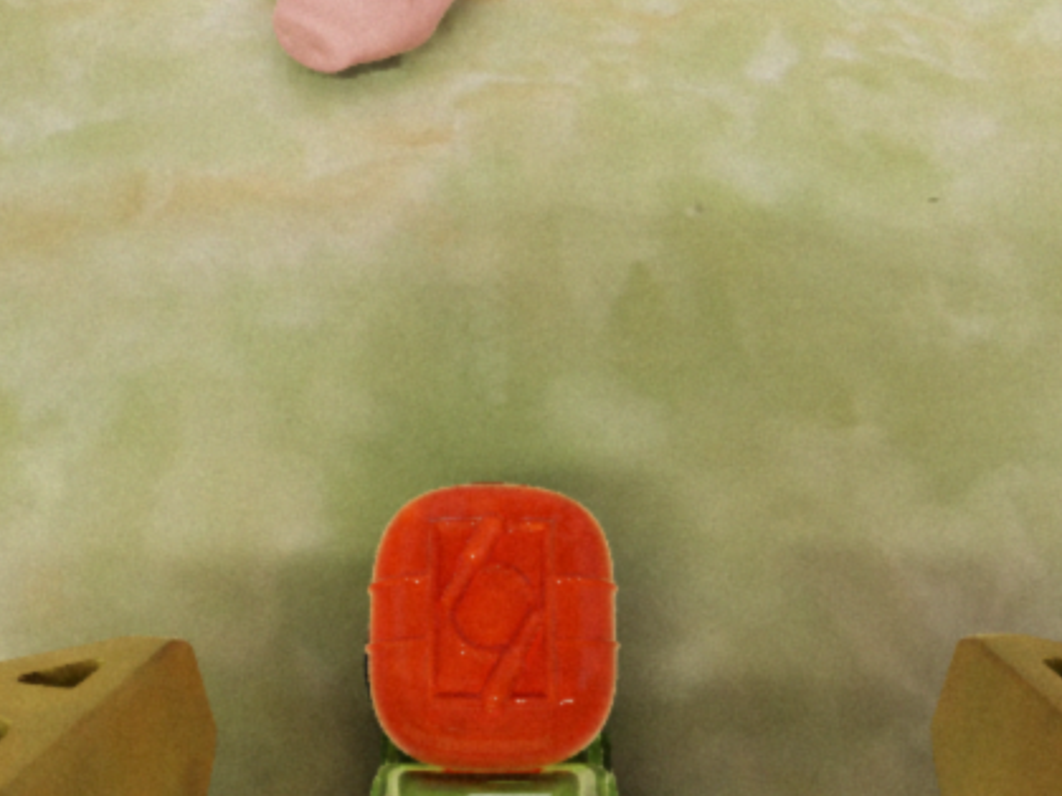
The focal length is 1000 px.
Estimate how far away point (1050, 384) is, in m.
0.149
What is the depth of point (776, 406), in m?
0.145
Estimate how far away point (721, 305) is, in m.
0.153
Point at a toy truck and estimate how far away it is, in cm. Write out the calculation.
Location: (470, 599)
Edge pixels: (375, 709), (610, 709)
Apparent size = 610 - 375 = 235 px
Real size ≈ 2.3 cm
Distance = focal length * real size / apparent size = 1000 * 2.3 / 235 = 9.8 cm
